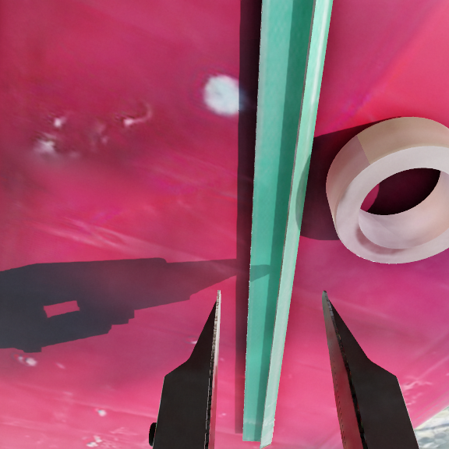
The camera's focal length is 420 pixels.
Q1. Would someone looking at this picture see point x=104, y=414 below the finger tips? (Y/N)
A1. Y.

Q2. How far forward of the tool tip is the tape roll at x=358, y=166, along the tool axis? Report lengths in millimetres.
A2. 6 millimetres.

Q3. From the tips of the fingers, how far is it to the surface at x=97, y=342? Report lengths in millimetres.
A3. 96 millimetres.

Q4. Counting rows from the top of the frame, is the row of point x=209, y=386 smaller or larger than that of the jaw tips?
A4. Larger.

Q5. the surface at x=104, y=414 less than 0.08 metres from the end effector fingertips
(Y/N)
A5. N.

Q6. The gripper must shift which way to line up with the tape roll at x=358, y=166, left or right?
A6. Right.

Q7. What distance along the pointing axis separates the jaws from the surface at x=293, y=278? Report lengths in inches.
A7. 0.7 inches.

